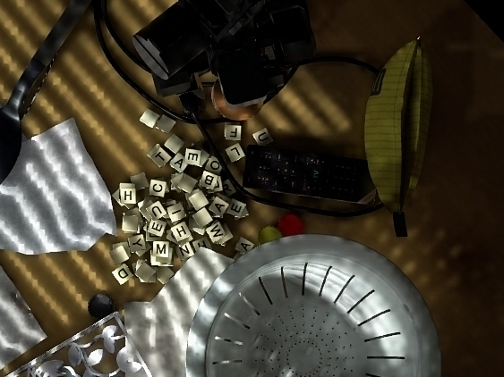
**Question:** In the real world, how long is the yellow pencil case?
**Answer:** 0.20 m.

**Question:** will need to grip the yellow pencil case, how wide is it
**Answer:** 0.08 m.

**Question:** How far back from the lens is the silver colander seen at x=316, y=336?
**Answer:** 1.40 m.

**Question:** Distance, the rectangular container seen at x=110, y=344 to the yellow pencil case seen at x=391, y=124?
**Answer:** 0.42 m.

